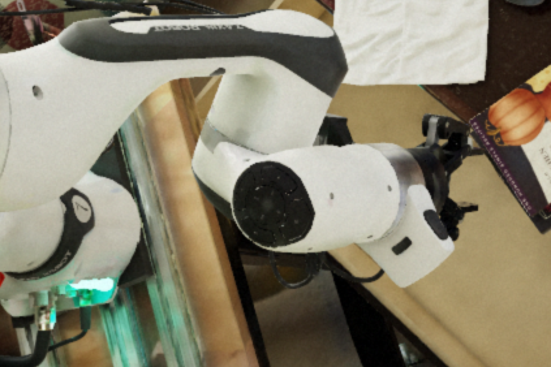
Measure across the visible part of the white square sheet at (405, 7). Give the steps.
True span ≈ 20.7 cm
Opposite edges: (334, 9), (488, 6)
Span in the image = √((488 - 334)² + (9 - 6)²) = 154 px
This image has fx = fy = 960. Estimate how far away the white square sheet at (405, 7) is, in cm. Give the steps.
Distance from the camera = focal length · true span / span in the image = 960 · 20.7 / 154 = 129.0 cm
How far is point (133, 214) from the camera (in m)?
1.225
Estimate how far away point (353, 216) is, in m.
0.780
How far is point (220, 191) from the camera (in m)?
0.814
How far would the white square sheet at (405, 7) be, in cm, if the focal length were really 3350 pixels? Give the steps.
Distance from the camera = focal length · true span / span in the image = 3350 · 20.7 / 154 = 450.3 cm
